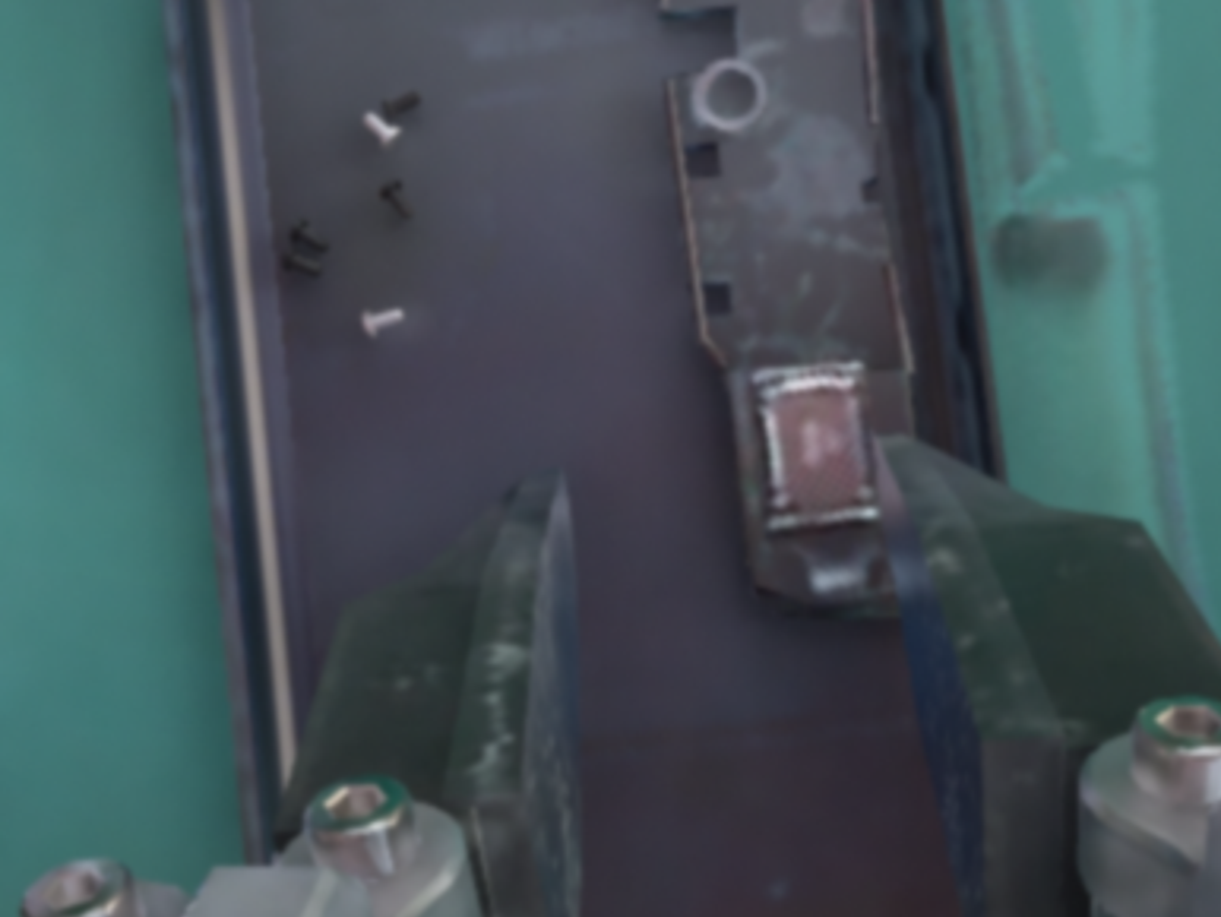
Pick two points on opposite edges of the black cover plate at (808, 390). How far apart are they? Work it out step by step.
Actual span ≈ 2.0 cm
Opposite edges: (686, 270), (888, 247)
Apparent span = √((888 − 686)² + (270 − 247)²) = 203 px
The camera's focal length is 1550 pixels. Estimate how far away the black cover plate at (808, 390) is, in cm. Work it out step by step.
Depth = focal length × actual span ÷ apparent span = 1550 × 2.0 ÷ 203 = 15.3 cm
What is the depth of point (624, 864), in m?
0.155
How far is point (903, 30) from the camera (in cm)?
15.5
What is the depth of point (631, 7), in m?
0.159
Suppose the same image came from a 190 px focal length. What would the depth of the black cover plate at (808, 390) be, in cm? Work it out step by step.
Depth = focal length × actual span ÷ apparent span = 190 × 2.0 ÷ 203 = 1.9 cm
